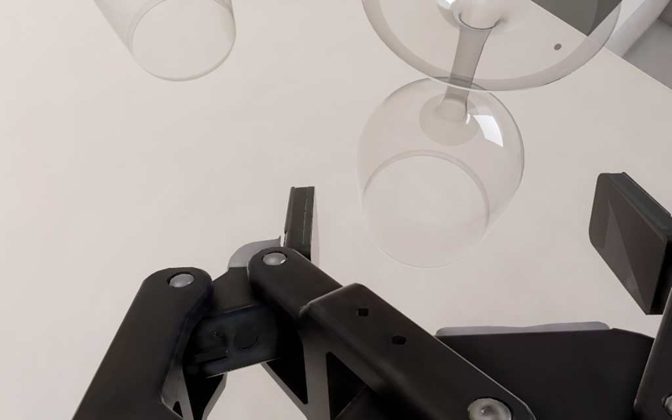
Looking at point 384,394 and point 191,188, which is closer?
point 384,394

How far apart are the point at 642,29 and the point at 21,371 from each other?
48.8cm

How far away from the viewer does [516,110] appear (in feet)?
0.840

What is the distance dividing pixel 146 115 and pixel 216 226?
66 millimetres

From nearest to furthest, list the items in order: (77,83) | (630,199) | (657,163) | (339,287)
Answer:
(339,287), (630,199), (657,163), (77,83)

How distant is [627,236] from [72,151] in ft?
0.740

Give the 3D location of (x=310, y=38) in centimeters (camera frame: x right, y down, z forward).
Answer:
(-1.2, -8.3, 27.5)

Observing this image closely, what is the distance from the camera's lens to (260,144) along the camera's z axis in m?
0.255

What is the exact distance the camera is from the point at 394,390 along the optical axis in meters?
0.081

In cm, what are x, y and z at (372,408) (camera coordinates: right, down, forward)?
(0.5, 2.9, 8.4)

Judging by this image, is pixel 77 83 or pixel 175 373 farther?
pixel 77 83

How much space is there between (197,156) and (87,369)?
3.85 inches

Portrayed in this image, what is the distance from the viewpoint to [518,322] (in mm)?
221

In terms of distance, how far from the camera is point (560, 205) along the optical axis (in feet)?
0.783

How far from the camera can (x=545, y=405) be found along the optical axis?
0.273 ft

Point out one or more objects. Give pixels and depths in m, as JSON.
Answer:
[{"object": "clear wine glass", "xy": [466, 150], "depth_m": 0.169}]

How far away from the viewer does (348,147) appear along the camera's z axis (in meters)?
0.253

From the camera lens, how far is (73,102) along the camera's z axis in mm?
267
